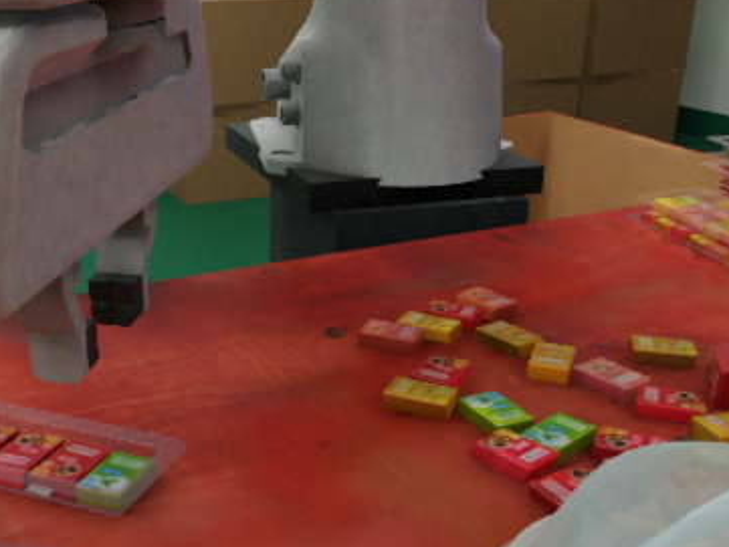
Input: For this photo, is the small red box at (x=507, y=449) or the surface at (x=564, y=309) closer to the camera?
Options: the surface at (x=564, y=309) | the small red box at (x=507, y=449)
Output: the small red box at (x=507, y=449)
Input: How far does the camera sit from the surface at (x=106, y=283)?
Options: 36.7 cm | 72.9 cm
Output: 36.7 cm
Input: what is distance of the surface at (x=719, y=285) to the camera
Options: 155.2 cm | 91.7 cm | 54.2 cm
Output: 54.2 cm
Input: Determine the distance from the small red box at (x=507, y=449) to the surface at (x=564, y=309).
Options: 16.2 cm | 30.1 cm
Output: 16.2 cm
Input: Is the surface at (x=562, y=408) in excess of 100 cm from the lens?
Options: Yes | No
Output: No
Input: How far away from the viewer does the surface at (x=273, y=338) sit?
Options: 70.3 cm | 45.4 cm
Output: 45.4 cm
Input: At what distance from the camera does the surface at (x=590, y=382) appear?
Options: 28.5 cm | 41.5 cm
Output: 41.5 cm
Input: Guess how far the surface at (x=204, y=299) is from the lens.
Options: 49.6 cm | 77.9 cm | 122.5 cm | 31.5 cm
Output: 49.6 cm
